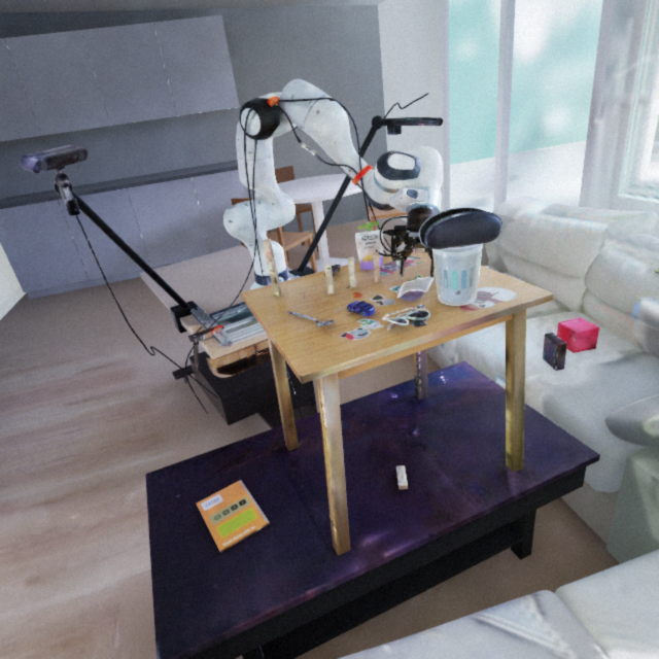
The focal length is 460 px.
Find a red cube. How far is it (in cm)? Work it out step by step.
Location: (578, 342)
Opposite edges: (575, 318), (581, 350)
Apparent size = sqrt((581 - 575)^2 + (350 - 318)^2) = 33 px
True size: about 13.9 cm
Distance = focal length * true size / apparent size = 460 * 13.9 / 33 = 193.8 cm
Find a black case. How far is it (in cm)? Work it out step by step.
Location: (437, 232)
Opposite edges: (419, 232), (502, 221)
Apparent size = sqrt((502 - 419)^2 + (232 - 221)^2) = 84 px
True size: about 16.6 cm
Distance = focal length * true size / apparent size = 460 * 16.6 / 84 = 90.9 cm
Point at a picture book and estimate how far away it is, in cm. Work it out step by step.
Location: (222, 521)
Opposite edges: (208, 528), (256, 501)
Apparent size = sqrt((256 - 208)^2 + (528 - 501)^2) = 55 px
True size: about 14.1 cm
Distance = focal length * true size / apparent size = 460 * 14.1 / 55 = 117.9 cm
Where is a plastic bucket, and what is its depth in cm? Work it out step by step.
Location: (451, 275)
Opposite edges: (435, 278), (479, 273)
Apparent size = sqrt((479 - 435)^2 + (278 - 273)^2) = 44 px
True size: about 9.4 cm
Distance = focal length * true size / apparent size = 460 * 9.4 / 44 = 98.3 cm
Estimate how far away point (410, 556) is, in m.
1.158
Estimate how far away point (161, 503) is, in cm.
132.9
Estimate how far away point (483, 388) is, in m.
1.624
